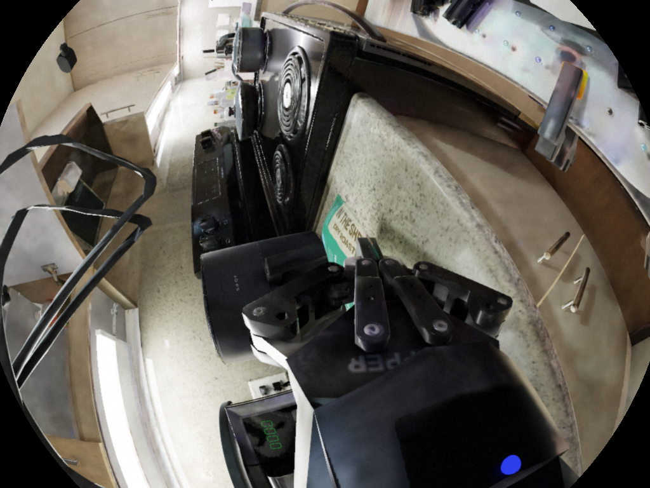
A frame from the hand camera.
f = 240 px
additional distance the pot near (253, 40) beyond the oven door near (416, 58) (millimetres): 260
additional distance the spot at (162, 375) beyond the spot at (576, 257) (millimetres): 178
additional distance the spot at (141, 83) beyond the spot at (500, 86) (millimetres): 273
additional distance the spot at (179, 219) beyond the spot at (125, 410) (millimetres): 475
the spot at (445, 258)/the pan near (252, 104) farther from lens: pan near (252, 104)
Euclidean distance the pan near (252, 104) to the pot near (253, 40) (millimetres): 246
